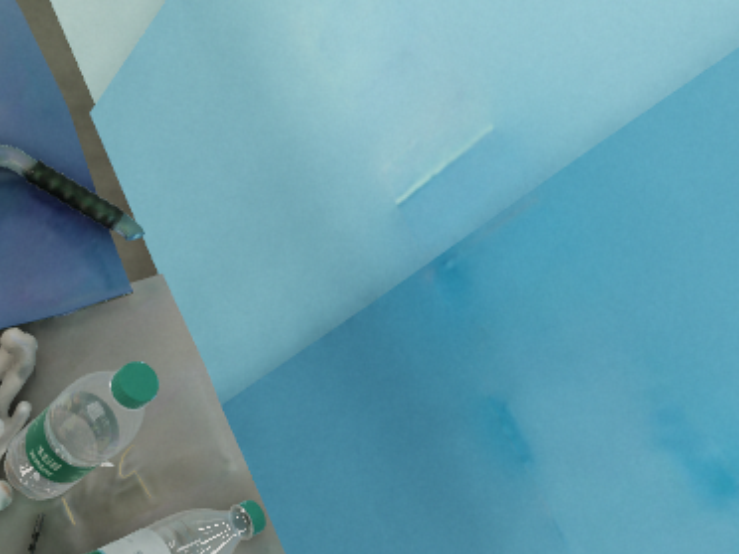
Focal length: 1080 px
[INFO] far object the point at (300, 16) vs the point at (712, 24): the point at (300, 16)
[INFO] far object the point at (418, 537) vs the point at (634, 453): the point at (418, 537)
[INFO] far object the point at (6, 20) vs the point at (392, 461): the point at (392, 461)
[INFO] 3D distance between the point at (300, 16) and the point at (418, 537): 0.78 m
[INFO] sensor-to-point at (243, 126) distance: 1.73 m
[INFO] distance between the point at (392, 461) and the point at (634, 453): 0.42 m
